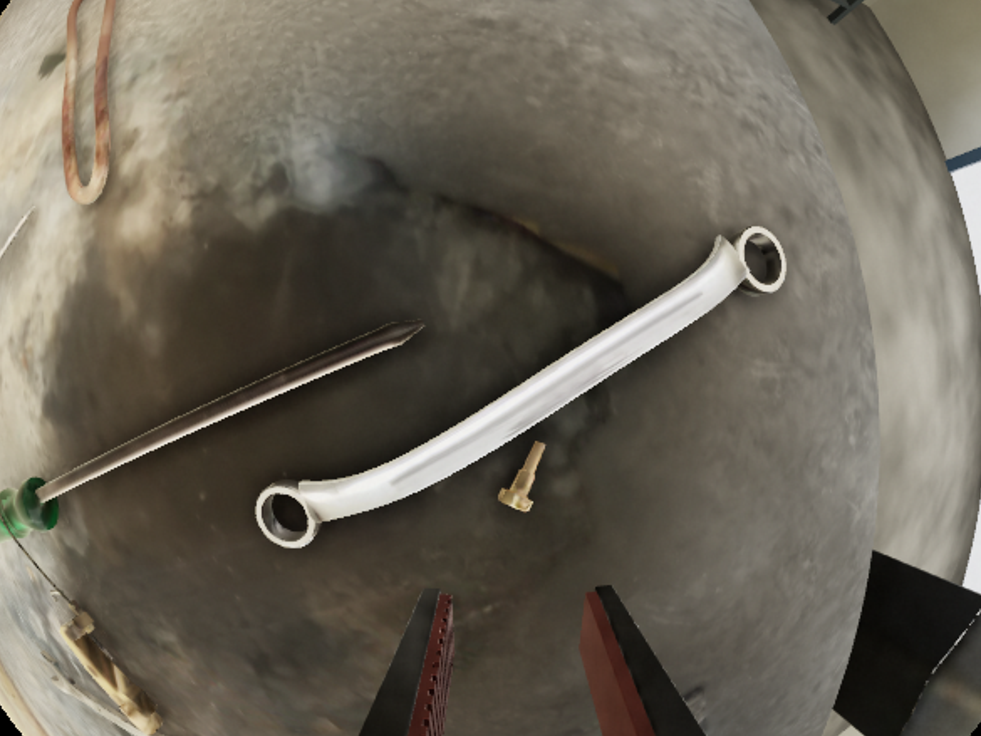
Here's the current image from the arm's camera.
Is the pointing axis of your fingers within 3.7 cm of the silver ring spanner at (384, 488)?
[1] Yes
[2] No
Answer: [2] No
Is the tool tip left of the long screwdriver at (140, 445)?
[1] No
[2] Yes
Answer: [1] No
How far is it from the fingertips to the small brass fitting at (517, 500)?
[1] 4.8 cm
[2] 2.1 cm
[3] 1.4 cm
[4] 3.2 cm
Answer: [1] 4.8 cm
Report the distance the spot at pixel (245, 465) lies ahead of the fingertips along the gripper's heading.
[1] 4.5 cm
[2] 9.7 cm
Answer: [1] 4.5 cm
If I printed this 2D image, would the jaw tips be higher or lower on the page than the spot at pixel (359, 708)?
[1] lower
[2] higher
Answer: [2] higher
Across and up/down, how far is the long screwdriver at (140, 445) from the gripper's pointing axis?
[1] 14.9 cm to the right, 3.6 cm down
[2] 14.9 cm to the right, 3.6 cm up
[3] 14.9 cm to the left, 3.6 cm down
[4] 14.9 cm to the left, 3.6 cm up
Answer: [4] 14.9 cm to the left, 3.6 cm up
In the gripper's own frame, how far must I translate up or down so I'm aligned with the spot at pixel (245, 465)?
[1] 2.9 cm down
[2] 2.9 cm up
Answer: [2] 2.9 cm up
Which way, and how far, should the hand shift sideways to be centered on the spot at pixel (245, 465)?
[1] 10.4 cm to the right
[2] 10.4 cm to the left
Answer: [2] 10.4 cm to the left
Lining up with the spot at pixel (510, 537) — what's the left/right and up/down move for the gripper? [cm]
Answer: 0.0 cm to the left, 0.2 cm up
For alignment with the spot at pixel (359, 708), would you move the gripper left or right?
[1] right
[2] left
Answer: [2] left
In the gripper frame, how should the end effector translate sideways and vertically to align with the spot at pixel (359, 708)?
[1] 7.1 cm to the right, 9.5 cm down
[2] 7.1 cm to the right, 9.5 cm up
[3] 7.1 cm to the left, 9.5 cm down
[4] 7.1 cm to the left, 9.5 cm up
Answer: [3] 7.1 cm to the left, 9.5 cm down
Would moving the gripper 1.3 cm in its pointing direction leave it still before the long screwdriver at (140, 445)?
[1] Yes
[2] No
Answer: [1] Yes
